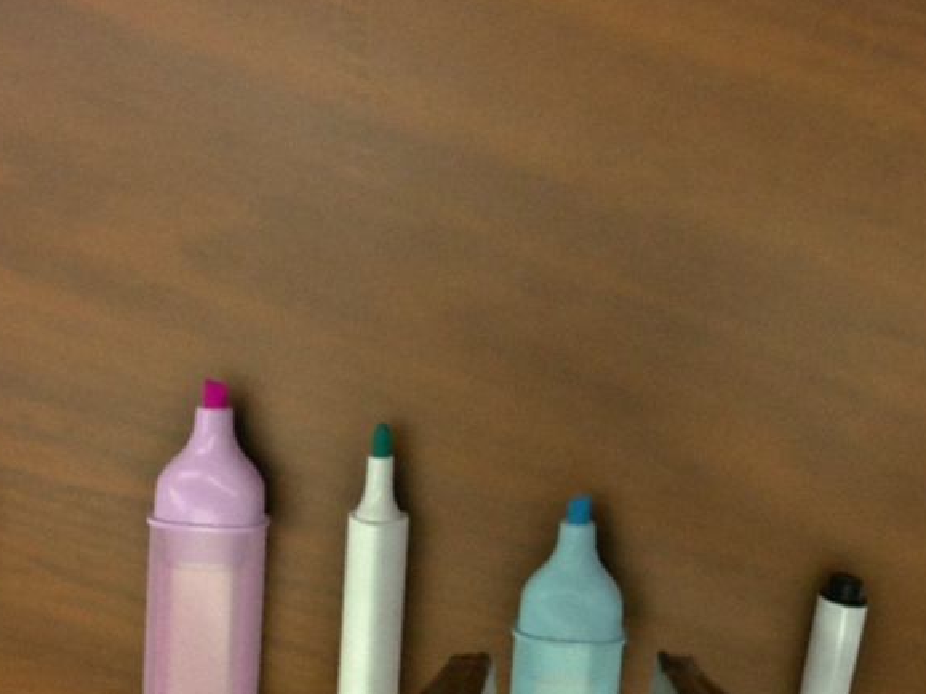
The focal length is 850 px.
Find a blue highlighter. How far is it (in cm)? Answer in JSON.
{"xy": [554, 677], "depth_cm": 17.9}
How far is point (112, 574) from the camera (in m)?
0.192
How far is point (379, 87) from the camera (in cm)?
17.6
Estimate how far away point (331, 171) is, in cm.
17.9
